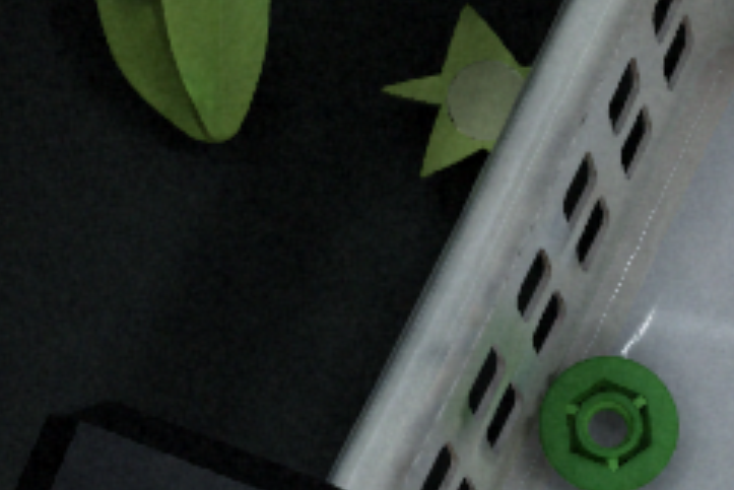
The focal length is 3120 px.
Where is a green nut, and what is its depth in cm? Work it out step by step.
Pixel: (564, 451)
Endpoints: (539, 426), (679, 426)
Apparent size = 679 − 539 = 140 px
Physical size ≈ 3.4 cm
Distance = focal length × physical size / apparent size = 3120 × 3.4 / 140 = 75.8 cm
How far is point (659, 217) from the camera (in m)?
0.80
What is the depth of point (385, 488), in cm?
67.5
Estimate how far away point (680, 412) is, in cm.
78.1
